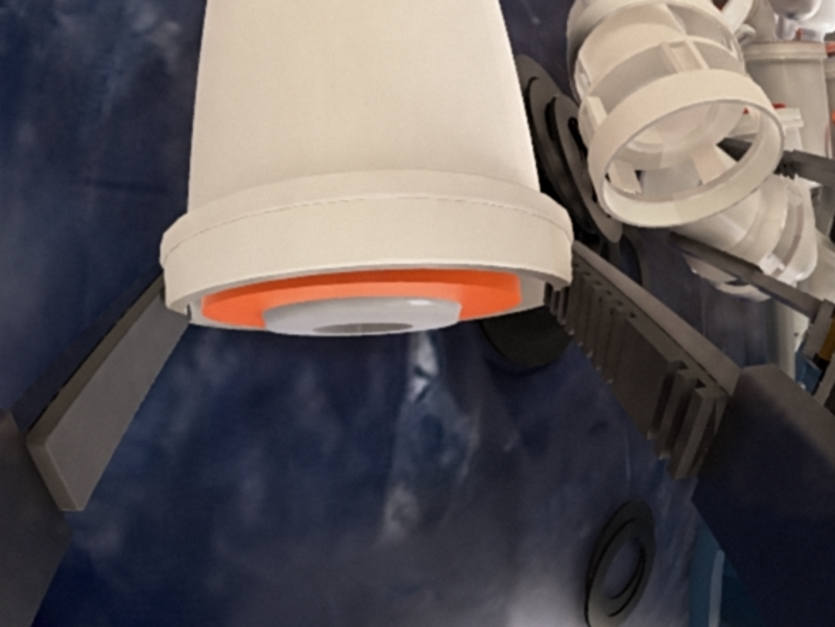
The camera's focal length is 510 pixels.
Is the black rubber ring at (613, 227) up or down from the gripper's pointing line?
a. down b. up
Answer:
a
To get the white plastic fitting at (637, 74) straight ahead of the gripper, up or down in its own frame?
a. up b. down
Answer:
a
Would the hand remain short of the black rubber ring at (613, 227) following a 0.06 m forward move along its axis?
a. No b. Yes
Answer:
b
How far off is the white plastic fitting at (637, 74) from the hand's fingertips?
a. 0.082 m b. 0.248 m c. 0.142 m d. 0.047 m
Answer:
c
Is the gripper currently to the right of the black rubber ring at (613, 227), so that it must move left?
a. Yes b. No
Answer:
b
